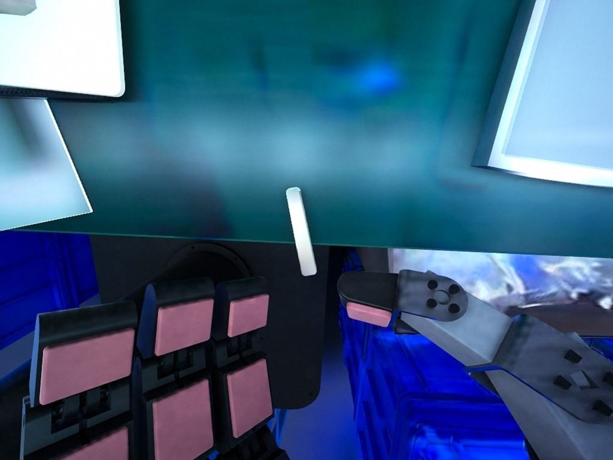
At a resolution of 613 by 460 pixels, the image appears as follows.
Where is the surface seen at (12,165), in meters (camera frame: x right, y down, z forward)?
(-0.210, -0.046, 0.175)

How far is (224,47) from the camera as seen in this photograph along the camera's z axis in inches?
6.12

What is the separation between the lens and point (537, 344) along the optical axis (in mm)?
86

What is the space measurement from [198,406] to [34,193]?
0.196 m

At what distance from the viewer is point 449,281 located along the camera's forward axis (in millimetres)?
105

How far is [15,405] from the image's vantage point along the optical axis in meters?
0.184

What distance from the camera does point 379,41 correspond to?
0.499ft

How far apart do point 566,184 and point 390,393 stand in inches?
14.05

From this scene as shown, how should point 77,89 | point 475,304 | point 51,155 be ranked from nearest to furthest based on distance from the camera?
1. point 475,304
2. point 77,89
3. point 51,155

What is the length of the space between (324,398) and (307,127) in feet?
4.238

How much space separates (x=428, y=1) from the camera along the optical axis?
5.76 inches

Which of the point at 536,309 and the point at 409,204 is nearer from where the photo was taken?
the point at 409,204

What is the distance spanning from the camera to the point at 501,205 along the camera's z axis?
0.570 feet

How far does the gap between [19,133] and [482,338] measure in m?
0.298

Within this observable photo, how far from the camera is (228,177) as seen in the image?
0.175 m

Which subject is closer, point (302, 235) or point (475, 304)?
point (475, 304)

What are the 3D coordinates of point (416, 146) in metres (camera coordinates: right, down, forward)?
(0.075, -0.056, 0.166)

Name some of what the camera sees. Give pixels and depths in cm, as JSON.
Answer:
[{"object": "crate", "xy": [361, 347], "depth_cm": 58.2}, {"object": "white stick", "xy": [298, 218], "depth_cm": 17.6}]
